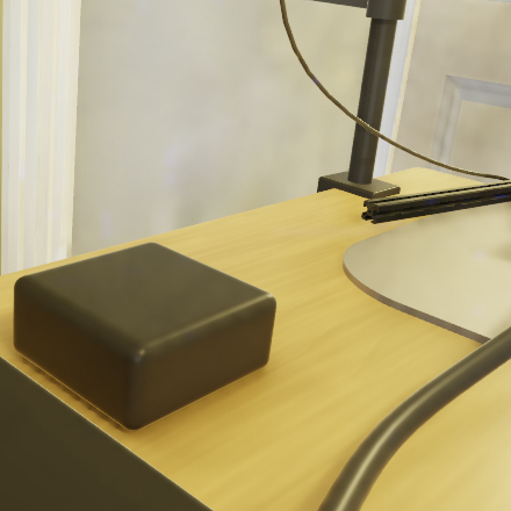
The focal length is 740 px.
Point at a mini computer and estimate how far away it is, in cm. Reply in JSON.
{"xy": [145, 337], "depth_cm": 38.3}
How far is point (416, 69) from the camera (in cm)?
177.7
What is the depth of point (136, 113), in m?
1.333
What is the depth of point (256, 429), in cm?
40.4
